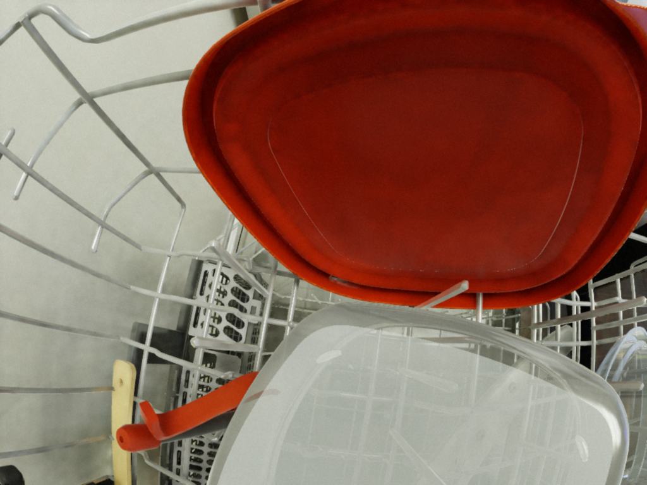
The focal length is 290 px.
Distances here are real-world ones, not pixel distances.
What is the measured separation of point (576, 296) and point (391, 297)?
0.34m

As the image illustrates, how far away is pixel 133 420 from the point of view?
0.20 meters

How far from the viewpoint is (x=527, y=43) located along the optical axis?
46 millimetres

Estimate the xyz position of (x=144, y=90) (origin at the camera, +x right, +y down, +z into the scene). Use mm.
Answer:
(-242, -205, 308)

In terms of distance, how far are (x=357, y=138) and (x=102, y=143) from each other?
0.33 meters

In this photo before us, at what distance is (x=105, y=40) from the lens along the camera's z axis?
2.78 inches

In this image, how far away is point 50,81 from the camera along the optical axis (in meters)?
0.16

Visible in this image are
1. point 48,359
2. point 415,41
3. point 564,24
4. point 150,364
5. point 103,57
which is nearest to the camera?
point 564,24

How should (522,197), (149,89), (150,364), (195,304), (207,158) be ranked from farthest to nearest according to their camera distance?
(150,364) > (149,89) > (195,304) > (207,158) > (522,197)

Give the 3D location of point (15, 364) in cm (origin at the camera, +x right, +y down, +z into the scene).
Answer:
(-30.1, 11.9, 15.3)

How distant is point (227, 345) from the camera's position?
0.12 m

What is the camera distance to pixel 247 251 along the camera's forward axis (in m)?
0.55

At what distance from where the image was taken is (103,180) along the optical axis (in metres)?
0.28

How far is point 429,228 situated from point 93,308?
0.38m

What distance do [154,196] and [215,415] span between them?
0.38 meters

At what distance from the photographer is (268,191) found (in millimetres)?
125

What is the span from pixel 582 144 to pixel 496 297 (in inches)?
4.36

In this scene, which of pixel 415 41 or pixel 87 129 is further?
pixel 87 129

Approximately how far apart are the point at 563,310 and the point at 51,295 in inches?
43.54

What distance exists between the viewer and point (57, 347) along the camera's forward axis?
214 mm

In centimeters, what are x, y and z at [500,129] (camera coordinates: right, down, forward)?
(5.0, -3.2, 6.9)

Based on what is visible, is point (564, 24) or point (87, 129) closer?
point (564, 24)

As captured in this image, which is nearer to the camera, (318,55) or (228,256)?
(318,55)
